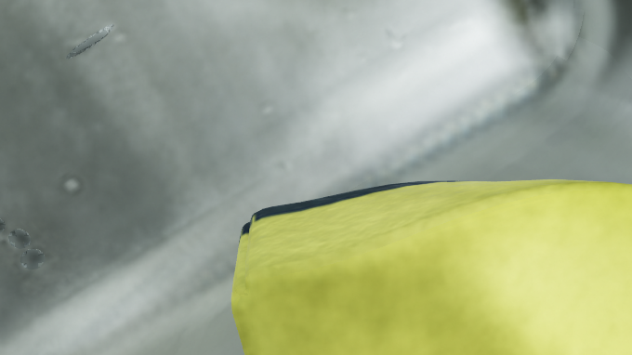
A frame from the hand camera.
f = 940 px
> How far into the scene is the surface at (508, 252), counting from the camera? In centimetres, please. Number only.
13.3
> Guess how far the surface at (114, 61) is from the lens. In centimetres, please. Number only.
37.0
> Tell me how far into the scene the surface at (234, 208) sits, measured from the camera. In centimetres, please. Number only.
39.3
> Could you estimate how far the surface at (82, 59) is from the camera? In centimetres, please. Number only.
37.0
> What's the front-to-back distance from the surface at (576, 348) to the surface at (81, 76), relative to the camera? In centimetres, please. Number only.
23.4
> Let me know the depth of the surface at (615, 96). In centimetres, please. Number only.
32.5
